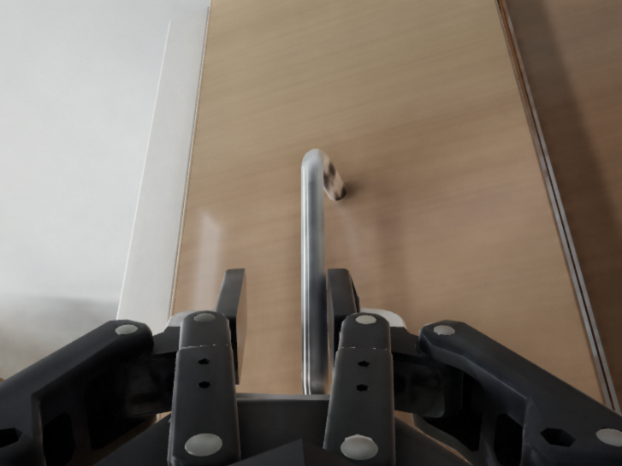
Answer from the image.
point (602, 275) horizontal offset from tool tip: 11 cm to the right
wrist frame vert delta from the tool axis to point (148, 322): 4 cm down
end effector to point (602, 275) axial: 3 cm
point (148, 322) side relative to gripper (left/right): left
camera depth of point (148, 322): 28 cm
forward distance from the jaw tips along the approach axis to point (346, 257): 3 cm
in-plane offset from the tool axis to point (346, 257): 2 cm to the right / 0 cm up
